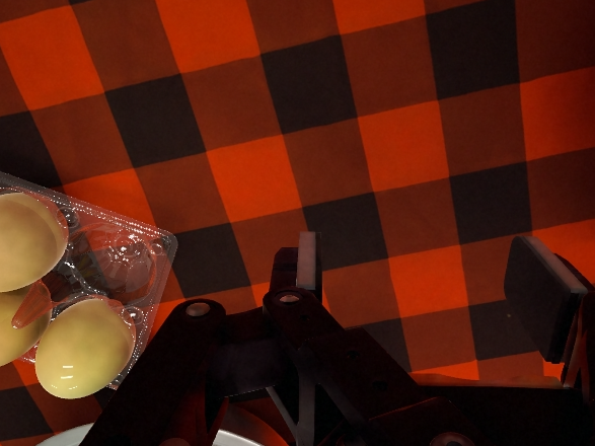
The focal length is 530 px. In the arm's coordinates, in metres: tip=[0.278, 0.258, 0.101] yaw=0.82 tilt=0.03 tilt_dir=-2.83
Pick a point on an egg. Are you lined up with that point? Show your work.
Egg: pixel (15, 249)
Where the gripper would land: (381, 163)
Gap right in the image ≈ -0.165 m
Gap up in the image ≈ -0.031 m
Image right, in the arm's axes = (cos(yaw), sin(yaw)) = (cos(0.82), sin(0.82)) = (0.682, 0.731)
Image up, in the arm's axes = (-sin(yaw), cos(yaw)) = (-0.731, 0.682)
Move = gap right × image right + gap up × image up = -0.165 × (0.682, 0.731) + (-0.031) × (-0.731, 0.682) = (-0.090, -0.142) m
New position = tip + move = (0.278, 0.258) + (-0.090, -0.142) = (0.188, 0.116) m
Length of the move = √((-0.090)² + (-0.142)²) = 0.168 m
Lined up (within 0.02 m)? 0.168 ≥ 0.02, so no
